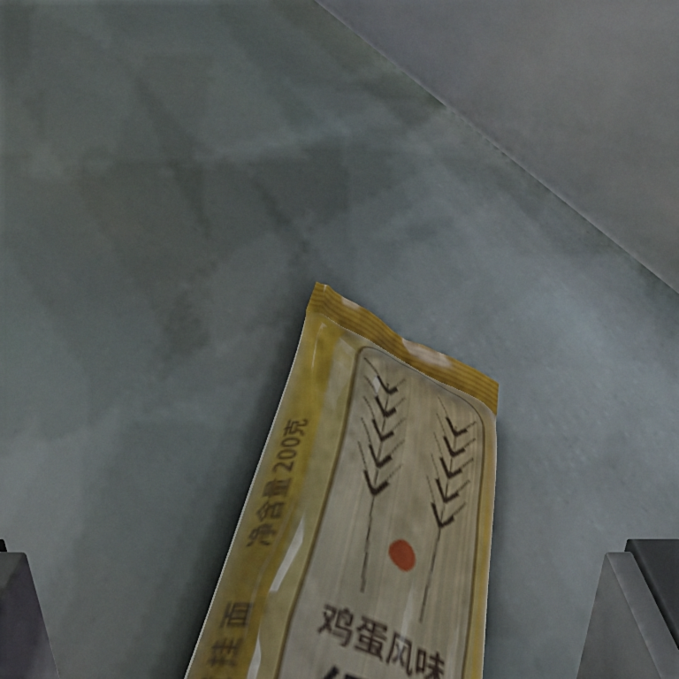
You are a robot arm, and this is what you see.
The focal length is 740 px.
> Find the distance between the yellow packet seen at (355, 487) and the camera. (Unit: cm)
20.7 cm
